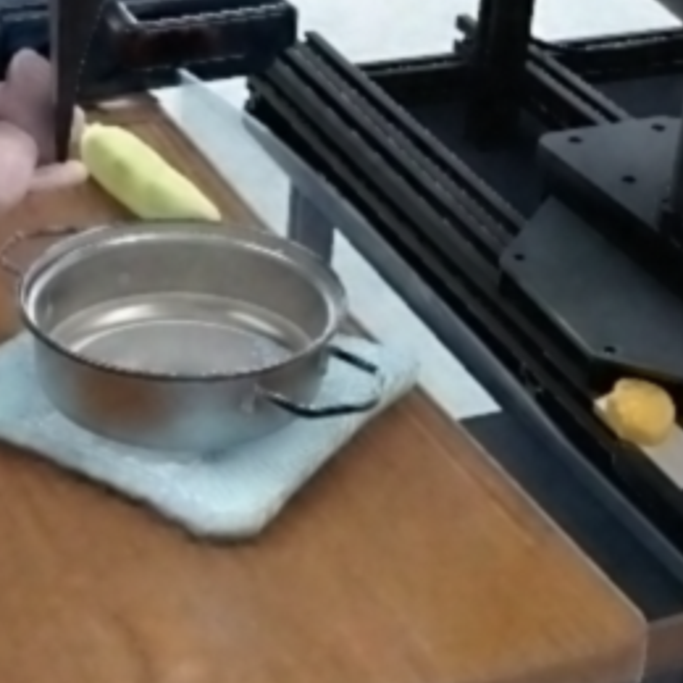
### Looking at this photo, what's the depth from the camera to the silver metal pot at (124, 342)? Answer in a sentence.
Seen from the camera, the silver metal pot at (124, 342) lies at a depth of 23.6 inches.

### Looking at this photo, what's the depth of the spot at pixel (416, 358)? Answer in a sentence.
Seen from the camera, the spot at pixel (416, 358) lies at a depth of 23.6 inches.

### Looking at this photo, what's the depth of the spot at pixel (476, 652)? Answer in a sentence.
Seen from the camera, the spot at pixel (476, 652) lies at a depth of 19.3 inches.

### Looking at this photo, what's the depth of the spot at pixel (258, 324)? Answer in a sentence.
Seen from the camera, the spot at pixel (258, 324) lies at a depth of 24.1 inches.

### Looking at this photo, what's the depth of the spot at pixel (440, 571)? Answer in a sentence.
Seen from the camera, the spot at pixel (440, 571) lies at a depth of 20.5 inches.

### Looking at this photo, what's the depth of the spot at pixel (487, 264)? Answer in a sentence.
Seen from the camera, the spot at pixel (487, 264) lies at a depth of 30.2 inches.

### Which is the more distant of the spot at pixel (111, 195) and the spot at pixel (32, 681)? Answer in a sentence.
Looking at the spot at pixel (111, 195) and the spot at pixel (32, 681), the one further back is the spot at pixel (111, 195).

